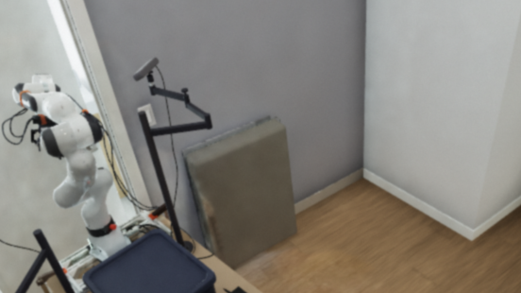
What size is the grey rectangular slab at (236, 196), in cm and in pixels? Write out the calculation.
Actual size ≈ 62.6 cm
Endpoints: (198, 207), (291, 182)
Size in the image = √((291 - 198)² + (207 - 182)²) = 96 px
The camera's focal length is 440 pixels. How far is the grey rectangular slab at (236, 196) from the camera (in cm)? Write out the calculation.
Distance = focal length × actual size / size in the image = 440 × 62.6 / 96 = 286.9 cm
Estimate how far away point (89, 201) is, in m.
1.953
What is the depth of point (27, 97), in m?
1.728
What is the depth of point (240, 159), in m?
2.535
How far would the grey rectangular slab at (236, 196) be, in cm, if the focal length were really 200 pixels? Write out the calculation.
Distance = focal length × actual size / size in the image = 200 × 62.6 / 96 = 130.4 cm
